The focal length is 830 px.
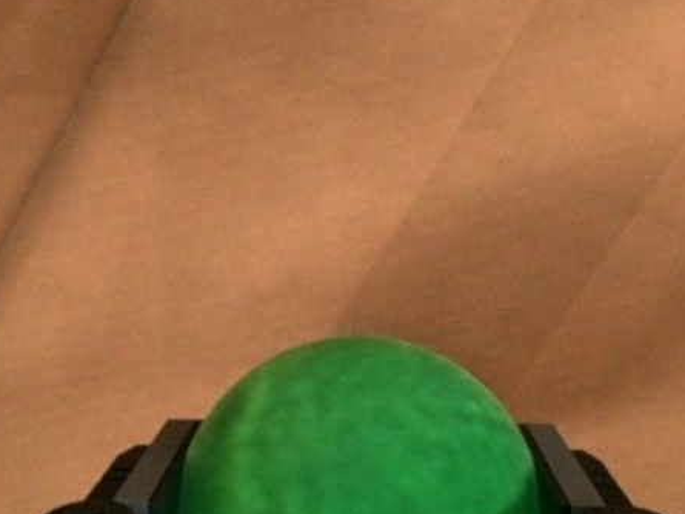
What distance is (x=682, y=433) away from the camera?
0.703 feet

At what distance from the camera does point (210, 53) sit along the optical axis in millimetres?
202

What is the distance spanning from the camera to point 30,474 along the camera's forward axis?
22.3 cm

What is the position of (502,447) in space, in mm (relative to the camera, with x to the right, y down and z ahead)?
(24, 29, 124)

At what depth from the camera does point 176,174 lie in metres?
0.207

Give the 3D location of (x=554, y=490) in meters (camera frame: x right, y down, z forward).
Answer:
(0.032, 0.035, 0.120)

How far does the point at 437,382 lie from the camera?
12.7cm

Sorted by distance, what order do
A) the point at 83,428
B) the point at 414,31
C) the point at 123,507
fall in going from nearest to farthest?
the point at 123,507 < the point at 414,31 < the point at 83,428

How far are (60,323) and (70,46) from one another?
0.238ft

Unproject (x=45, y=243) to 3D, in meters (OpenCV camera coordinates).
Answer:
(-0.075, -0.003, 0.211)

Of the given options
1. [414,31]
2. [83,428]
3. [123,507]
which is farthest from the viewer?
[83,428]

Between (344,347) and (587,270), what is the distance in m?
0.098

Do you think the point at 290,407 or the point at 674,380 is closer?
the point at 290,407

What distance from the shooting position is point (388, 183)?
206mm

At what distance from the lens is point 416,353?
134 mm

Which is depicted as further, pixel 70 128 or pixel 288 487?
pixel 70 128

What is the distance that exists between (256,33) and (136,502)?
0.400 feet

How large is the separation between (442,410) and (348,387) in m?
0.014

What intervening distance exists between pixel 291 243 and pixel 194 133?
36 mm

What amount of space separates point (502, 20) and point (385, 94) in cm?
3.3

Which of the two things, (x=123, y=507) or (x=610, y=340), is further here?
(x=610, y=340)

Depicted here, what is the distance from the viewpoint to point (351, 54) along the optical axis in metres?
0.201

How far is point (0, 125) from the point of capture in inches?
6.61
